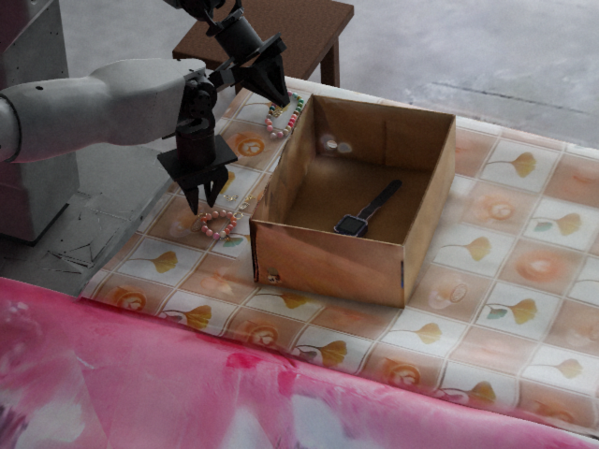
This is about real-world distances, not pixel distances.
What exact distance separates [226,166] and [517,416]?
699mm

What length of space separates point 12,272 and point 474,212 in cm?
80.4

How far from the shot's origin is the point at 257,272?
2972 millimetres

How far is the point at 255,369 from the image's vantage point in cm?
278.4

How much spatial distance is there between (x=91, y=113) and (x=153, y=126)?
11.9 centimetres

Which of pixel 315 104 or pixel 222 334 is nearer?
pixel 222 334

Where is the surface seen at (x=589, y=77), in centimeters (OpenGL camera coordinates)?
(58.2, 29.6, -414.5)

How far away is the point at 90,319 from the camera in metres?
2.895

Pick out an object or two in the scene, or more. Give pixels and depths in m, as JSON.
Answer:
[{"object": "multicolour bead bracelet", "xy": [291, 121], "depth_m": 3.258}, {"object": "brown cardboard box", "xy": [354, 171], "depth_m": 3.166}]

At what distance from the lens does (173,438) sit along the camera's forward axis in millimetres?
2695

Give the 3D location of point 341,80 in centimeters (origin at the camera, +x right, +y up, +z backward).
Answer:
(8.4, 29.0, -416.6)

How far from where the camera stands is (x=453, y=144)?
3097 mm

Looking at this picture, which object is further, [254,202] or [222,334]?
[254,202]

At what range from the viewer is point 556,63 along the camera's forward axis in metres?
4.185

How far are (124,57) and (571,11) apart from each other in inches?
36.98

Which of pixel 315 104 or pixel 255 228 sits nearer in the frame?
pixel 255 228

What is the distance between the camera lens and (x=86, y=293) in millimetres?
2966

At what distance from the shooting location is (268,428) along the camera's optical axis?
2.699 metres
